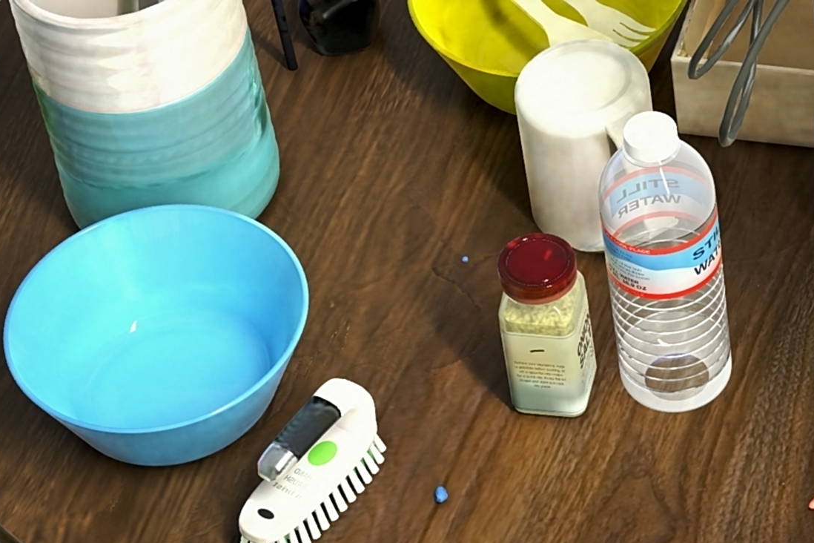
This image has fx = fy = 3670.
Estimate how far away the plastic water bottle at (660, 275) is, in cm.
201.1
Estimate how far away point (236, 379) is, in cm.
212.6
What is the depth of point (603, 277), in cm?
215.0
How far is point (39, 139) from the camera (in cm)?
229.5
